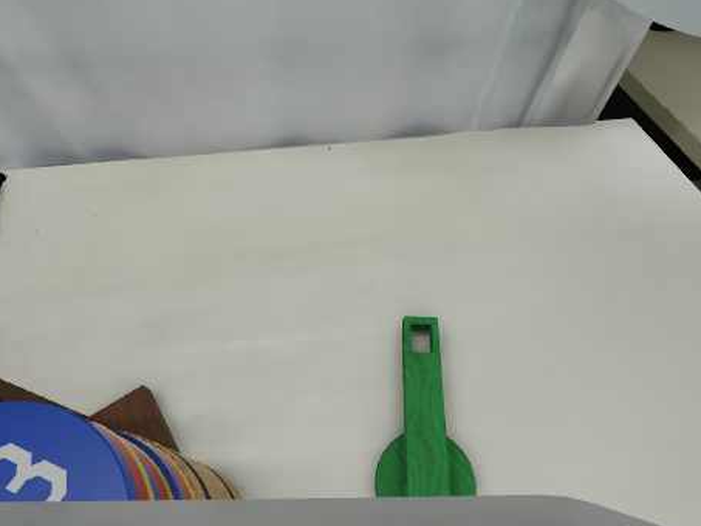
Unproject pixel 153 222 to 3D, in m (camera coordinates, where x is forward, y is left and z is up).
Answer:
(0.431, 0.206, 0.042)

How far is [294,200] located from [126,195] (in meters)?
0.190

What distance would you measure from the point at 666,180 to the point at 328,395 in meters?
0.488

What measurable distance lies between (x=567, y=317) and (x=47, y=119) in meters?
0.588

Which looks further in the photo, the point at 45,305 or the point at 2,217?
the point at 2,217

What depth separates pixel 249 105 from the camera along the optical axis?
452 mm

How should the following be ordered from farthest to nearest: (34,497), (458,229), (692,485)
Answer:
(458,229) > (692,485) > (34,497)

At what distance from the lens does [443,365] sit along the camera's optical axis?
31.8 cm

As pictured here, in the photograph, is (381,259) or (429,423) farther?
(381,259)

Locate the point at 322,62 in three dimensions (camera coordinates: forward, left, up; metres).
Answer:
(0.421, 0.025, 0.214)

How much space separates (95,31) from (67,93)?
0.086 meters

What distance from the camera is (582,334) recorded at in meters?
0.329

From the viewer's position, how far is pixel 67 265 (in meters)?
0.400

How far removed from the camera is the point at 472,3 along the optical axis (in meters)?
0.389

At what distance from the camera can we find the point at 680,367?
305mm

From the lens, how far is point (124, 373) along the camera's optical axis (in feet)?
1.079

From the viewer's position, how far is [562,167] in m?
0.466
